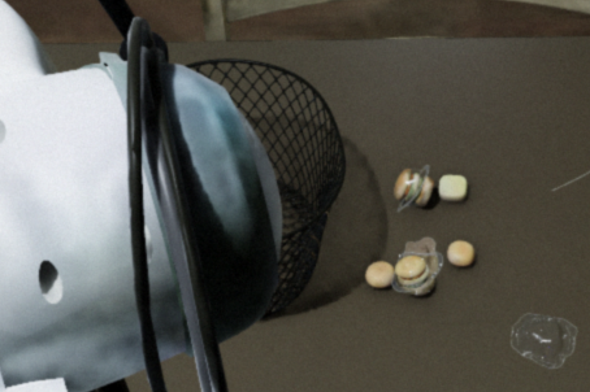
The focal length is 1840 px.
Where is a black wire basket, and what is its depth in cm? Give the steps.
Pixel: (329, 191)
Endpoints: (251, 61), (313, 273)
Apparent size = √((313 − 251)² + (273 − 61)²) = 221 px
True size ≈ 17.6 cm
Depth = focal length × true size ÷ apparent size = 1840 × 17.6 ÷ 221 = 146.5 cm
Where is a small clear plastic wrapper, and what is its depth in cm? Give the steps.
Pixel: (546, 347)
Endpoints: (532, 359), (554, 316)
Apparent size = √((554 − 532)² + (359 − 316)²) = 48 px
True size ≈ 3.6 cm
Depth = focal length × true size ÷ apparent size = 1840 × 3.6 ÷ 48 = 138.0 cm
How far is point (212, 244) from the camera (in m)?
0.61
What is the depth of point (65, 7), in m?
2.98
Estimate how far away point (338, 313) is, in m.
1.41
